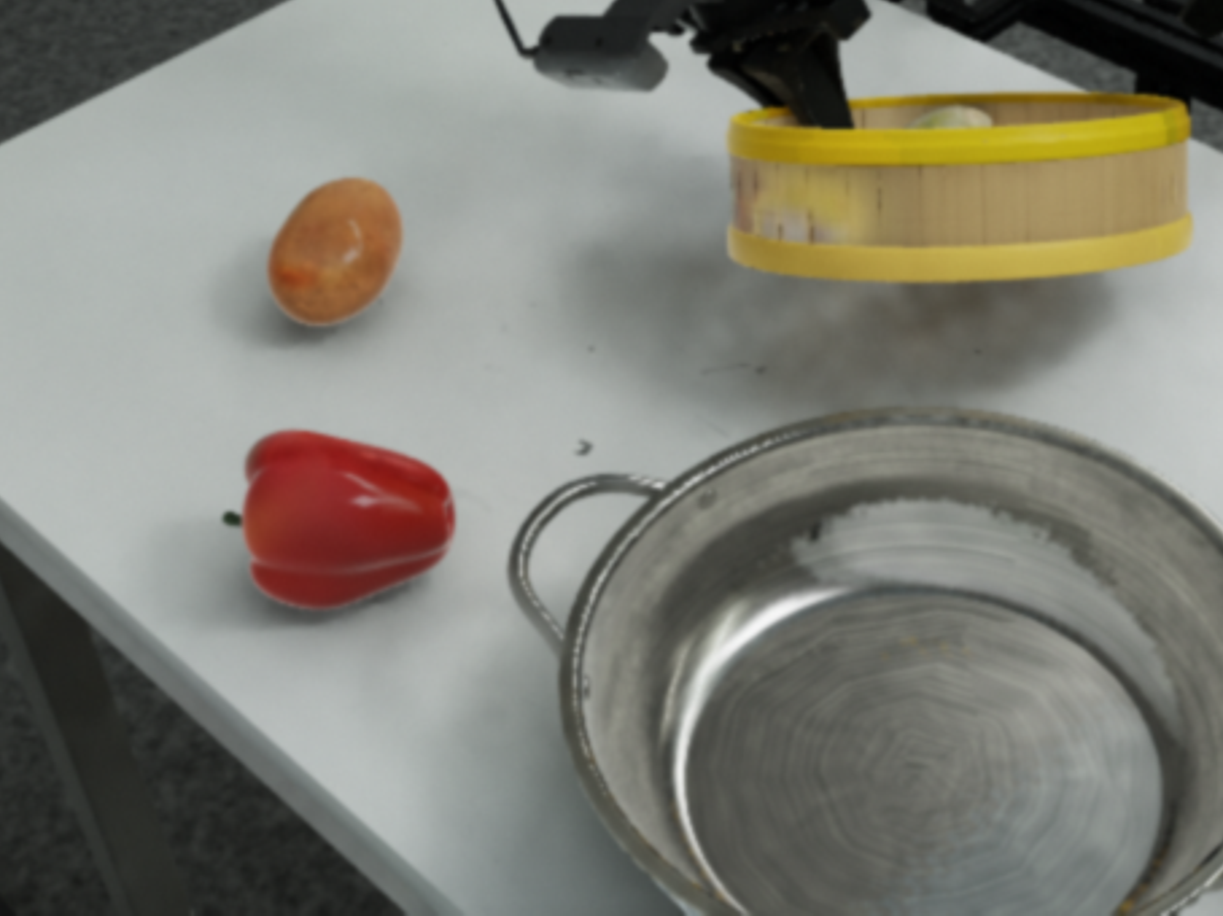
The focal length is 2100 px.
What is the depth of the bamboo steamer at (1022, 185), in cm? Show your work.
Real span: about 20.8 cm
Edge pixels: (730, 193), (1187, 181)
Apparent span = sqrt((1187 - 730)^2 + (193 - 181)^2) = 457 px
Distance from the camera = focal length * real span / apparent span = 2100 * 20.8 / 457 = 95.6 cm
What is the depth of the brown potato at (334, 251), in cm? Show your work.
Real span: about 6.1 cm
Edge pixels: (293, 210), (379, 296)
Apparent span = sqrt((379 - 293)^2 + (296 - 210)^2) = 122 px
Distance from the camera = focal length * real span / apparent span = 2100 * 6.1 / 122 = 105.0 cm
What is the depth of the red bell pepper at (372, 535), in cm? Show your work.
Real span: about 9.1 cm
Edge pixels: (242, 503), (446, 554)
Apparent span = sqrt((446 - 242)^2 + (554 - 503)^2) = 210 px
Distance from the camera = focal length * real span / apparent span = 2100 * 9.1 / 210 = 91.0 cm
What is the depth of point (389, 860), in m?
0.837
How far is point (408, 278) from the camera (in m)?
1.099
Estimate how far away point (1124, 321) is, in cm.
105.1
